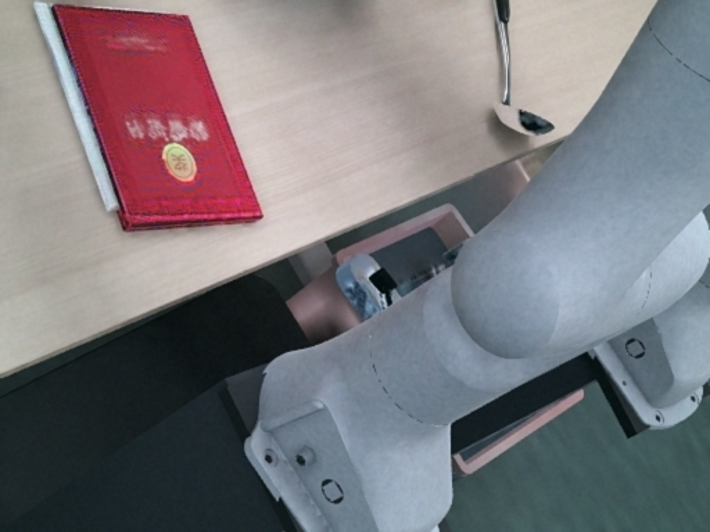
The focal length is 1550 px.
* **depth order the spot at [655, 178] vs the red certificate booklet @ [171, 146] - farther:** The red certificate booklet @ [171, 146]
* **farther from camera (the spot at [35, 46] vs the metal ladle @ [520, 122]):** The metal ladle @ [520, 122]
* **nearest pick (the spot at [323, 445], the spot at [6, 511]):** The spot at [323, 445]
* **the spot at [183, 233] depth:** 139 centimeters
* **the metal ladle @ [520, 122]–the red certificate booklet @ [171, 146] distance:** 48 centimeters
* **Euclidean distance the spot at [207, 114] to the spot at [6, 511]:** 60 centimeters
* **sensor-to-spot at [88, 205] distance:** 133 centimeters
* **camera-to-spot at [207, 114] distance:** 146 centimeters
